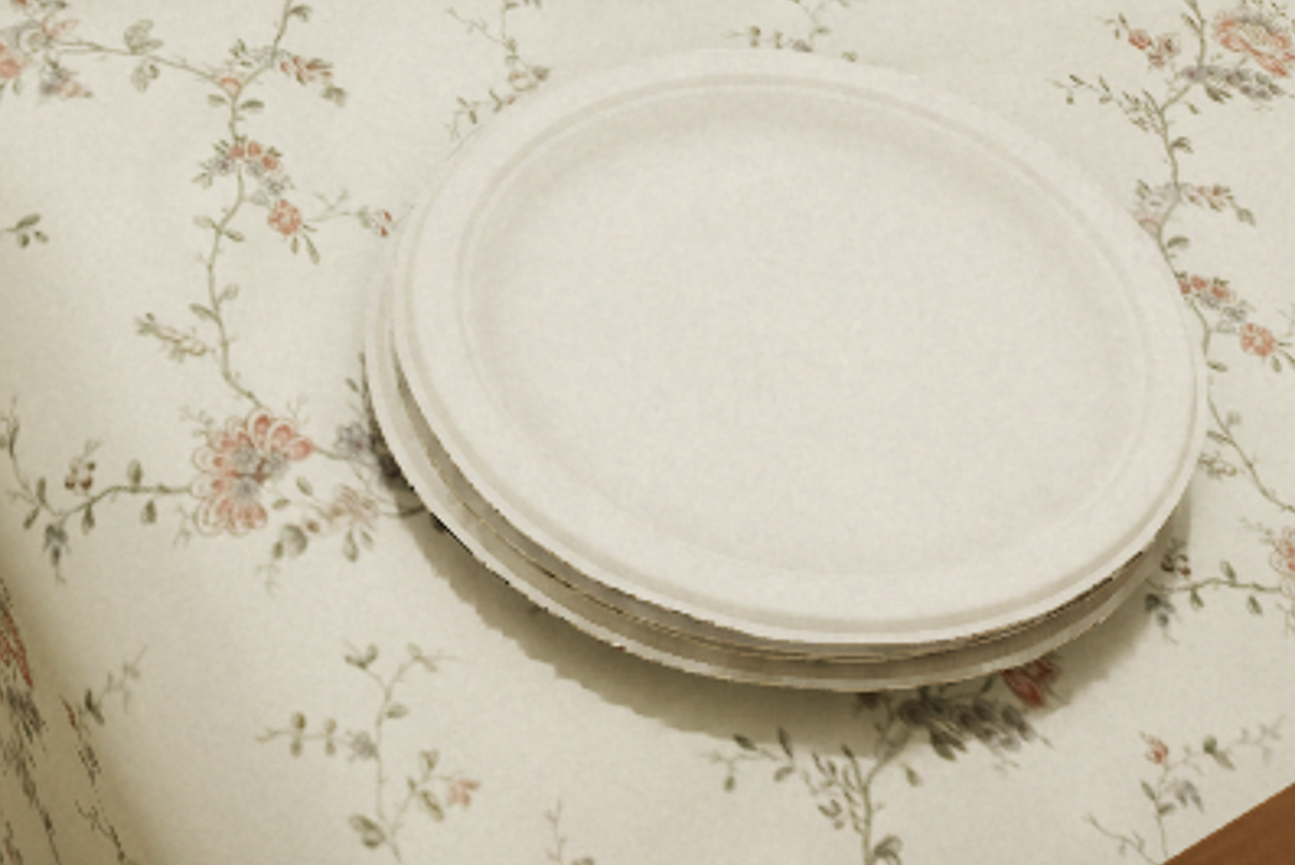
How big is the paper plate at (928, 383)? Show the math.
Real size ≈ 25.2 cm
Edge pixels: (408, 222), (1193, 470)
Size in pixels = √((1193 − 408)² + (470 − 222)²) = 823 px
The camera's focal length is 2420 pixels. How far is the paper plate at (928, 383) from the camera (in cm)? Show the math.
Distance = focal length × real size / size in pixels = 2420 × 25.2 / 823 = 74.1 cm
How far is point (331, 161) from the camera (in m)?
0.80
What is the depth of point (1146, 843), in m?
0.70
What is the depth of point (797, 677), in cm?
67.1
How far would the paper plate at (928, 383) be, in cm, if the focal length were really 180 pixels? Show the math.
Distance = focal length × real size / size in pixels = 180 × 25.2 / 823 = 5.5 cm
